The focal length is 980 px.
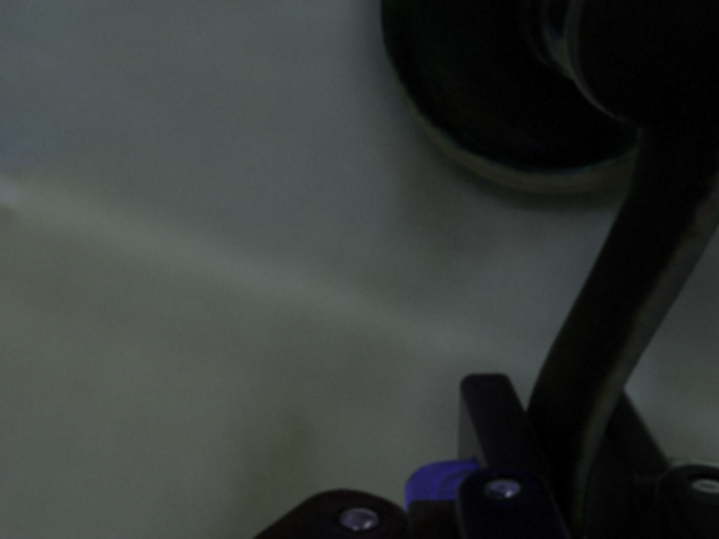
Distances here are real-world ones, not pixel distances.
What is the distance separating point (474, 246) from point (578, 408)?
5.5 centimetres

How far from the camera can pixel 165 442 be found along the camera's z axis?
195mm

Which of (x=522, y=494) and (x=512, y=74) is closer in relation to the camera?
(x=522, y=494)

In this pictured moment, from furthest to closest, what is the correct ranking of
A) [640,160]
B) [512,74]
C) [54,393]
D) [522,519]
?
1. [54,393]
2. [512,74]
3. [640,160]
4. [522,519]

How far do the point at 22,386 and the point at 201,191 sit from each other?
0.171ft

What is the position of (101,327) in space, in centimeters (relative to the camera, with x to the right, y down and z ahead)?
(-4.9, 1.1, 18.7)

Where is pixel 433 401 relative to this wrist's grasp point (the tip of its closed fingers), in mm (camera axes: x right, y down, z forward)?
(-15, -1, 28)

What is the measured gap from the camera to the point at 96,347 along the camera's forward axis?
0.616 ft

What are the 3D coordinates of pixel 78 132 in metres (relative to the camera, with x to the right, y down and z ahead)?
(-0.050, -0.024, 0.175)

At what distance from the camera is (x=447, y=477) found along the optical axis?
13.4cm

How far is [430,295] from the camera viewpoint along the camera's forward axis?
0.615 ft

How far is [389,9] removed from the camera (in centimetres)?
16.7

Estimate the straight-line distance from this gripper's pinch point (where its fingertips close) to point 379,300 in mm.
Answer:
40

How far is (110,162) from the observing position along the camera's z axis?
0.18 m

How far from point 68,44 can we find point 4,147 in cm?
2.2

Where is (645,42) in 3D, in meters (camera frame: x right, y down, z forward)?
(0.036, -0.029, 0.124)

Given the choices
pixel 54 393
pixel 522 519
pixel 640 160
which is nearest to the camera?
pixel 522 519

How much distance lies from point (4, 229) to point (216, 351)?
0.04 metres

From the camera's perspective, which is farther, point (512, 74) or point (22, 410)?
point (22, 410)

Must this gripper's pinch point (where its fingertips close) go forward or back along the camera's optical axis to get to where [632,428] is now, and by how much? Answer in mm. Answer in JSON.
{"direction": "back", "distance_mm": 25}

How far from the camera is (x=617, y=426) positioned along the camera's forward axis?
14.2 cm

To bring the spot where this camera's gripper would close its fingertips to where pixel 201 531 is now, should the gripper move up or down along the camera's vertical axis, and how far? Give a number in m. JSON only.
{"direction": "down", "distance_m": 0.027}

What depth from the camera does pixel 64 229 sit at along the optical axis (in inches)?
7.11

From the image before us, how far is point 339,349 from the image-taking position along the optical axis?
0.624 ft

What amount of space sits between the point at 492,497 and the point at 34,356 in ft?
0.35

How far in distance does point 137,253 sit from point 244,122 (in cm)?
3.2

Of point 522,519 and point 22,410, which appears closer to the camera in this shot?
point 522,519
